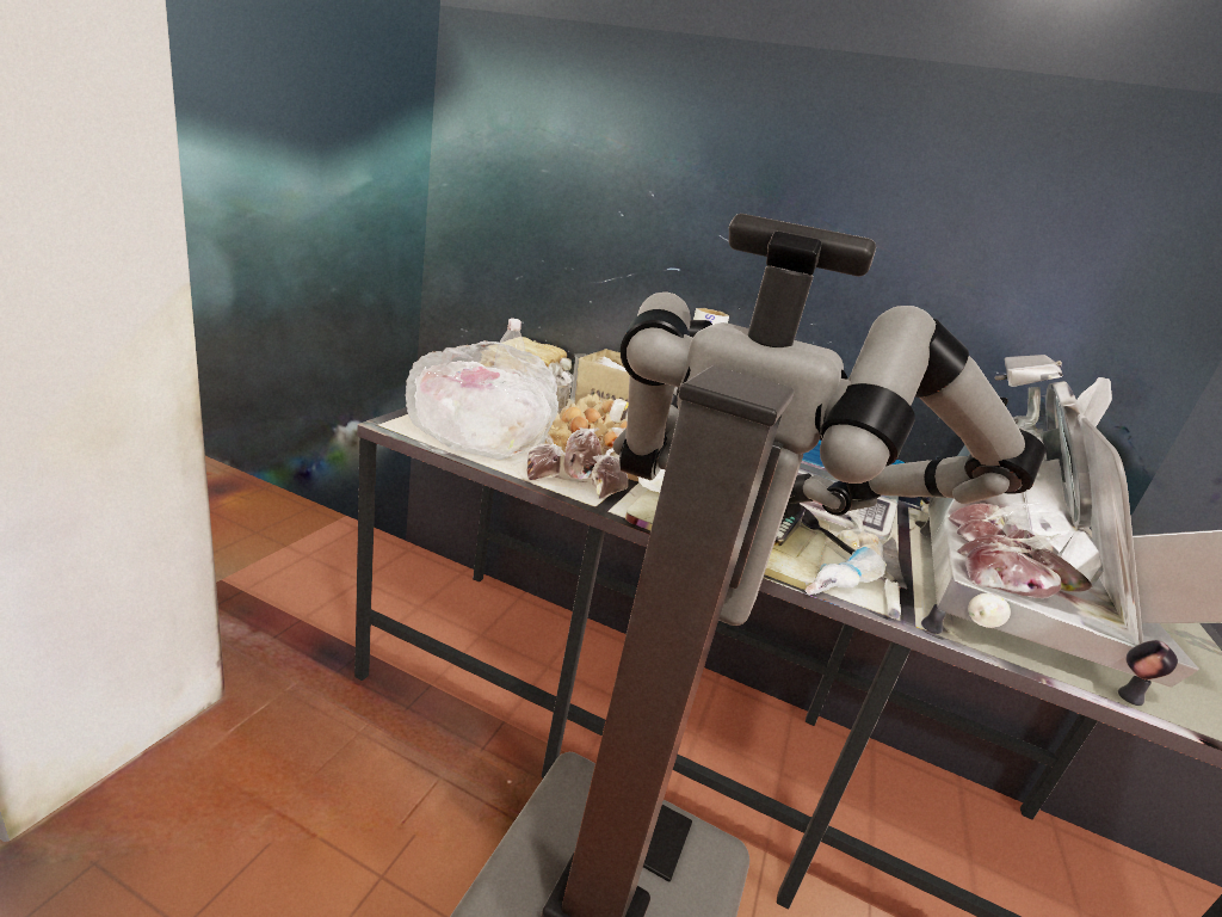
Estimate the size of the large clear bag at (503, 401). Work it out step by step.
Actual size: about 36.0 cm
Endpoints: (407, 382), (557, 413)
Size in pixels = sqrt((557 - 407)^2 + (413 - 382)^2) = 153 px
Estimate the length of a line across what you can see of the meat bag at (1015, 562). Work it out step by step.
Actual size: about 8.1 cm
Endpoints: (1008, 592), (1019, 547)
Size in pixels = sqrt((1019 - 1008)^2 + (592 - 547)^2) = 46 px
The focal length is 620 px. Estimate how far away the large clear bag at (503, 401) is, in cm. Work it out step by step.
Depth = focal length * actual size / size in pixels = 620 * 36.0 / 153 = 145.9 cm
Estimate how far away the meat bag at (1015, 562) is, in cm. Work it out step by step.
Depth = focal length * actual size / size in pixels = 620 * 8.1 / 46 = 109.2 cm
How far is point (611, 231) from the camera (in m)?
1.777
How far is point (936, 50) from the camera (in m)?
1.379
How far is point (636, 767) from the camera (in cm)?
88.6
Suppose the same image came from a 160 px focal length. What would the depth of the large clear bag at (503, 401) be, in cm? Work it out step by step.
Depth = focal length * actual size / size in pixels = 160 * 36.0 / 153 = 37.6 cm
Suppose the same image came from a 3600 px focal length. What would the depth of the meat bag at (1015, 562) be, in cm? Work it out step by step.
Depth = focal length * actual size / size in pixels = 3600 * 8.1 / 46 = 633.9 cm
